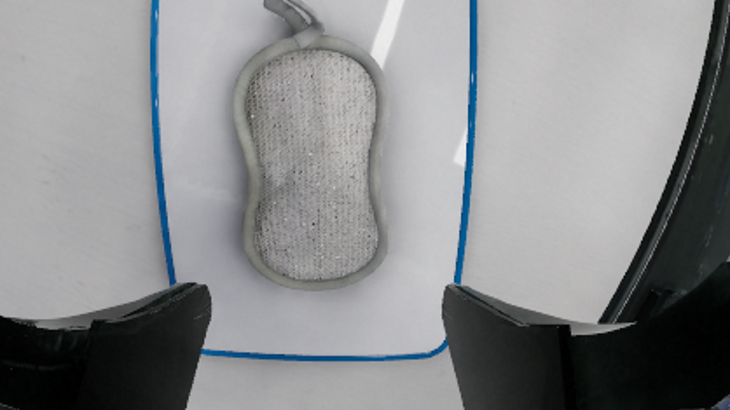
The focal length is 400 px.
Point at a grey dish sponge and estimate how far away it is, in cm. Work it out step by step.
Position in the image: (329, 184)
Endpoints: (237, 136), (385, 134)
Span in pixels = √((385 − 237)² + (136 − 134)²) = 148 px
True span ≈ 8.6 cm
Distance = focal length × true span / span in pixels = 400 × 8.6 / 148 = 23.2 cm
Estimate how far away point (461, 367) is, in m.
0.115
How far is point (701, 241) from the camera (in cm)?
27.8
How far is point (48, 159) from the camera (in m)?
0.255
